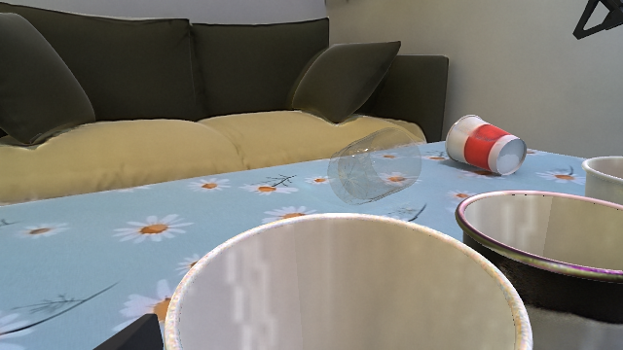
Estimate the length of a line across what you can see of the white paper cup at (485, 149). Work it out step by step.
Actual size: about 6.5 cm
Endpoints: (480, 168), (492, 124)
Size in the image = sqrt((492 - 480)^2 + (168 - 124)^2) = 46 px
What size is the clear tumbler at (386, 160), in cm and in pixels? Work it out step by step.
Actual size: about 11.1 cm
Endpoints: (331, 187), (418, 146)
Size in the image = sqrt((418 - 331)^2 + (187 - 146)^2) = 96 px
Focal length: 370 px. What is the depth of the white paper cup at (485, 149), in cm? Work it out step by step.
Distance = focal length * actual size / size in the image = 370 * 6.5 / 46 = 52.3 cm
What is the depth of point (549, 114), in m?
0.922
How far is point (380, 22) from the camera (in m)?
1.400
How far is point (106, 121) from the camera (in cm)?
114.2
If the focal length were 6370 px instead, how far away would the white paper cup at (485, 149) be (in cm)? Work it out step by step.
Distance = focal length * actual size / size in the image = 6370 * 6.5 / 46 = 900.1 cm
